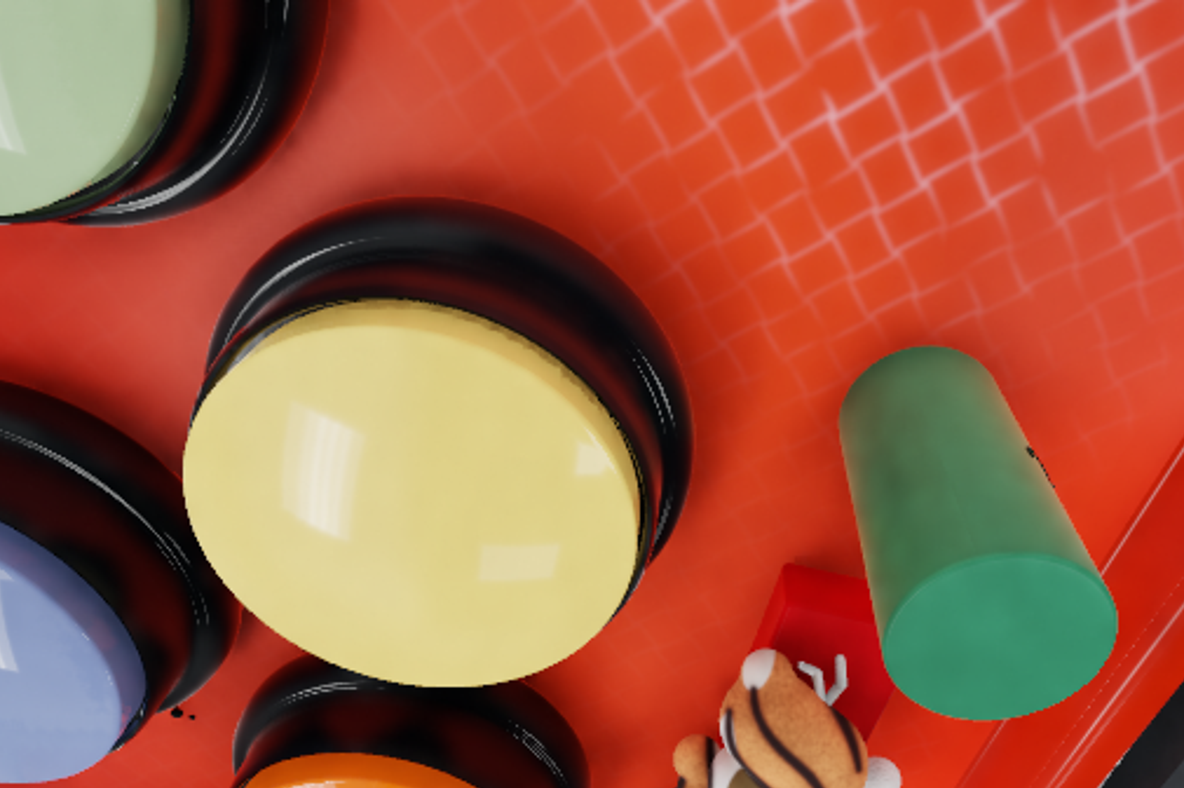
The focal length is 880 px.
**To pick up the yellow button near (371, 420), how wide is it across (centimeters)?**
8.0 cm

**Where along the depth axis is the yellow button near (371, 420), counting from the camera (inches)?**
4.9 in

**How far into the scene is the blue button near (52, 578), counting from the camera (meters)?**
0.154 m

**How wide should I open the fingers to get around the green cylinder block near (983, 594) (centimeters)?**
2.9 cm

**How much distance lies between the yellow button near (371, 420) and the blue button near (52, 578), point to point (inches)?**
3.0 in

